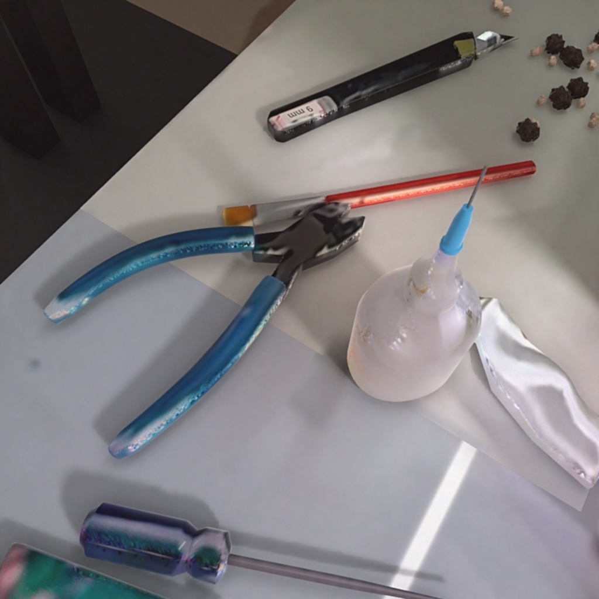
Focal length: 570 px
**how wide would u say the black utility knife is
In mm, please.**
17 millimetres

**The crumpled white strip is how far from the camera?
[A] 218 millimetres
[B] 126 millimetres**
A

**Tell which is farther away: the paint brush seen at (272, 214) or the glue bottle seen at (415, 336).
[A] the paint brush
[B] the glue bottle**
A

**How far away from the viewer does the black utility knife sit?
[A] 181 millimetres
[B] 283 millimetres**
B

**What distance is the screwdriver from the camera at?
[A] 368 millimetres
[B] 179 millimetres
[C] 758 millimetres**
B

